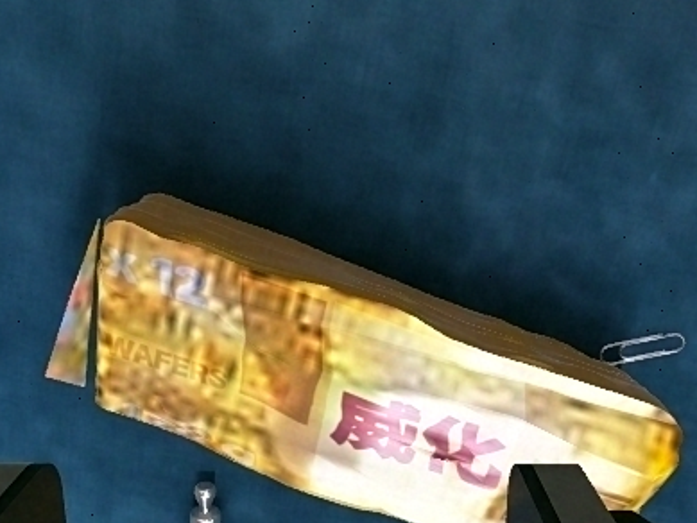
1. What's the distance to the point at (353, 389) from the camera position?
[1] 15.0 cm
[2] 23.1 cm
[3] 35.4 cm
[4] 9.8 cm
2
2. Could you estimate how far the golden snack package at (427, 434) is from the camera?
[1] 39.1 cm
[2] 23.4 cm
2
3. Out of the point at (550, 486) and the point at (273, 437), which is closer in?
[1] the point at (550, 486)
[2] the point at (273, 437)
1
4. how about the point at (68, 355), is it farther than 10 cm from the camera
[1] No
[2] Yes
2
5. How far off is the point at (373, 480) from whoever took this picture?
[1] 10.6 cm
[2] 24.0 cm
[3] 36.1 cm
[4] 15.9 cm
2
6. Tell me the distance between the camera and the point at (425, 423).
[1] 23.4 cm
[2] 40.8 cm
1
